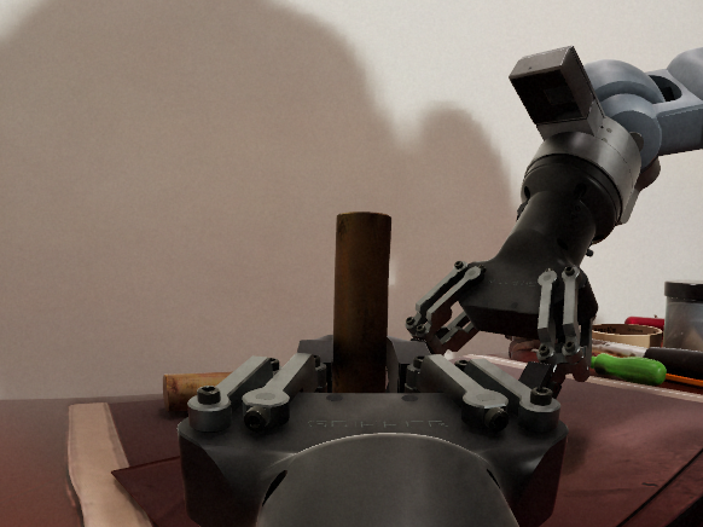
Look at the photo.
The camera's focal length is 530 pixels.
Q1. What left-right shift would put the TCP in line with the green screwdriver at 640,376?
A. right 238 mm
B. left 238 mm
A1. A

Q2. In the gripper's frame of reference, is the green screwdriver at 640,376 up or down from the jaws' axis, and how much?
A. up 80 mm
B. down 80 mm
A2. B

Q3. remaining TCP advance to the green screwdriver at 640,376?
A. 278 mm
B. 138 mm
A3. B

